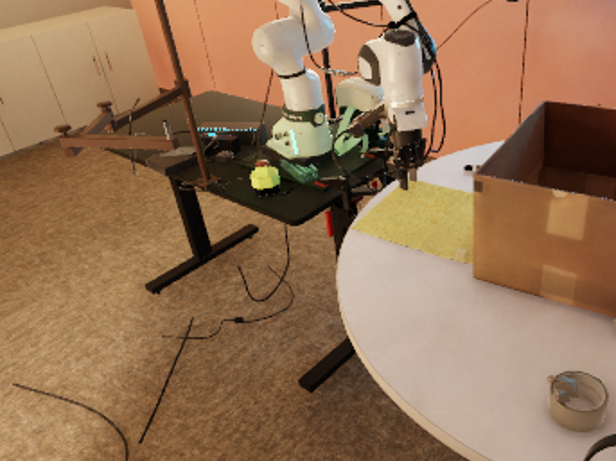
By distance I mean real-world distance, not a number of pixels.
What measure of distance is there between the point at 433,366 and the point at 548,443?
0.250 m

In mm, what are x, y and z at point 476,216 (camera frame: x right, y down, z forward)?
(356, -30, 1154)

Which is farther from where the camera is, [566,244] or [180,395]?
[180,395]

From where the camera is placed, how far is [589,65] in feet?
8.243

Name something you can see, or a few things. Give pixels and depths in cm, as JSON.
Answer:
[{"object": "brown cardboard box", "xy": [579, 173], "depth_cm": 142.8}]

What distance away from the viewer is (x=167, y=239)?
9.943ft

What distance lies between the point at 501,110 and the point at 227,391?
2017 mm

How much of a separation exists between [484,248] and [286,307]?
52.41 inches

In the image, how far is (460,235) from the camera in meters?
1.393

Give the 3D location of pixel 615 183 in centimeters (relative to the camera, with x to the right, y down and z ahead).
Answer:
(79.6, -12.2, 138.0)

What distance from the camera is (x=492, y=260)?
118.5 centimetres

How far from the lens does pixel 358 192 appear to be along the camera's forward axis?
1.643 metres

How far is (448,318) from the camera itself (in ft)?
3.764

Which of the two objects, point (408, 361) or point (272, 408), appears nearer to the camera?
point (408, 361)

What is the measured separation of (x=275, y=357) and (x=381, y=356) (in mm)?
1131

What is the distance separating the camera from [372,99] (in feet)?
5.628

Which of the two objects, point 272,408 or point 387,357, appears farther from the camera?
point 272,408

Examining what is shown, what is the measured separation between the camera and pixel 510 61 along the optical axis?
9.154ft
